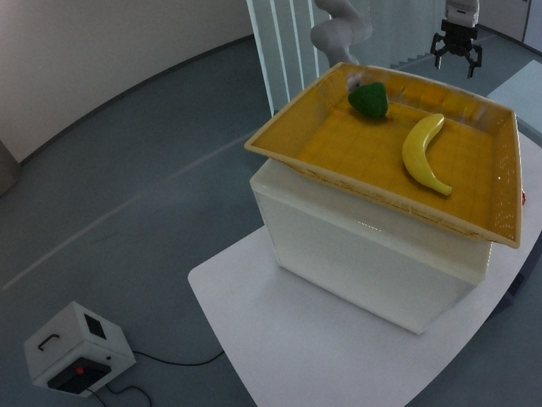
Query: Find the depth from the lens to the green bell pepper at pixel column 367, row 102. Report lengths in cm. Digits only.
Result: 46.7
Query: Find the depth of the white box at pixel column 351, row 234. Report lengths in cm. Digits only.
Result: 40.9
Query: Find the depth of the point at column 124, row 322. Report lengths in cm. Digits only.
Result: 144.9
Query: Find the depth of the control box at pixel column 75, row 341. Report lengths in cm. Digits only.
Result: 94.6
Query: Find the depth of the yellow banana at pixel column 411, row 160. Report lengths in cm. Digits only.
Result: 38.4
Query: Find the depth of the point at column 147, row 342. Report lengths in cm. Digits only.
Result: 135.6
